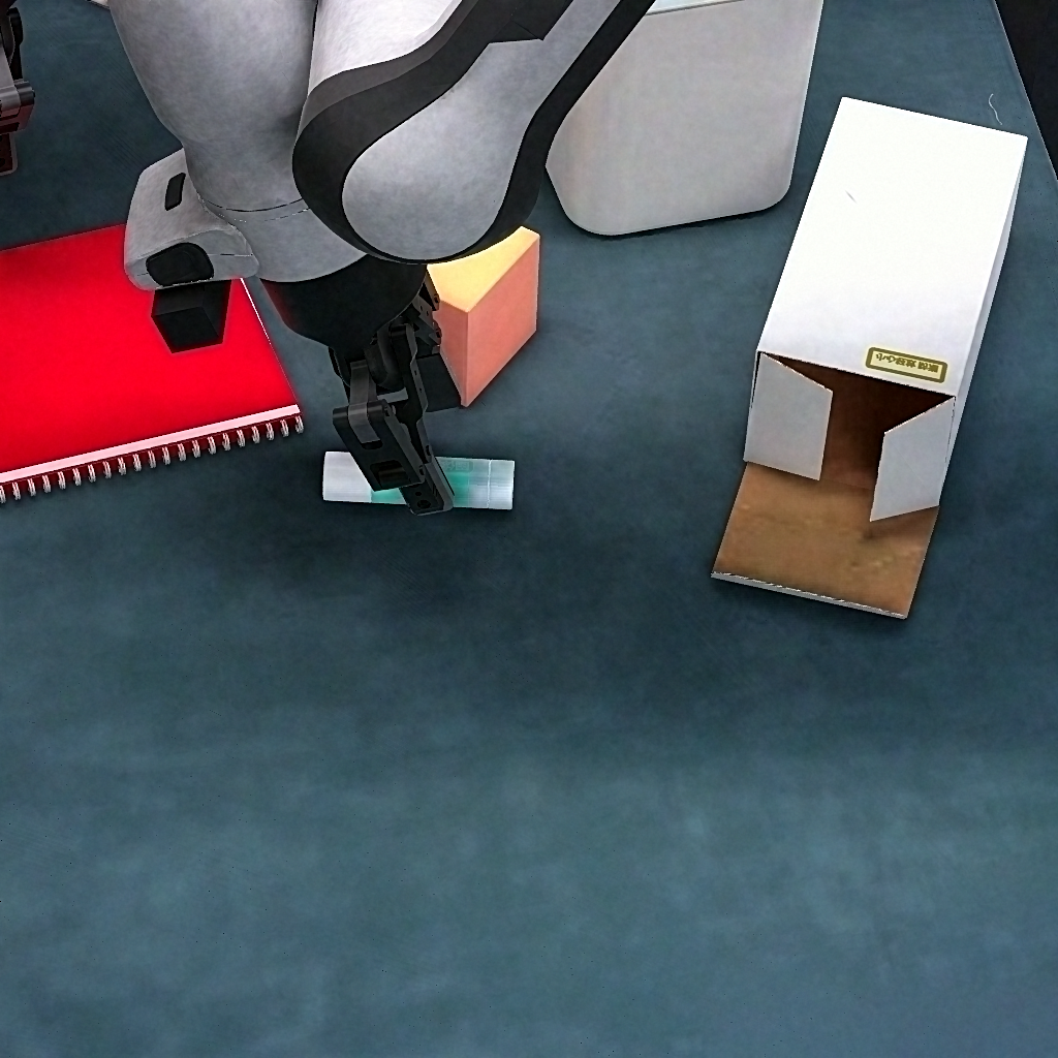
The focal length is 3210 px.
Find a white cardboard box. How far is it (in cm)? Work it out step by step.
Pixel: (819, 433)
Endpoints: (763, 329), (970, 383)
Size in pixels = √((970 - 763)² + (383 - 329)²) = 214 px
Physical size ≈ 10.5 cm
Depth = focal length · physical size / size in pixels = 3210 · 10.5 / 214 = 157.5 cm
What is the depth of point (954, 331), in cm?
158.7
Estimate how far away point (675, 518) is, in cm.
160.8
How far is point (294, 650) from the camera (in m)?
1.544
